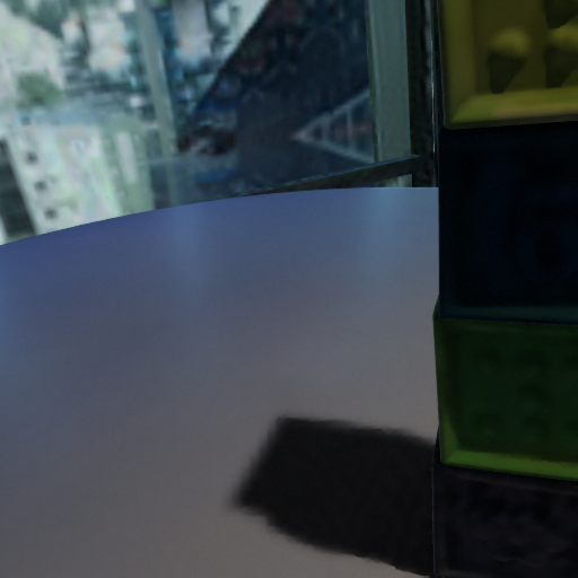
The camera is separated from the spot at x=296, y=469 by 11 inches.
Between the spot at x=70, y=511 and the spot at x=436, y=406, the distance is 7 inches.
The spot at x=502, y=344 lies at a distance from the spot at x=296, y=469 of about 5 inches.
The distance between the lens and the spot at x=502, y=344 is 7 inches.
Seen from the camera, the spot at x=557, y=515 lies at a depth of 8 inches.
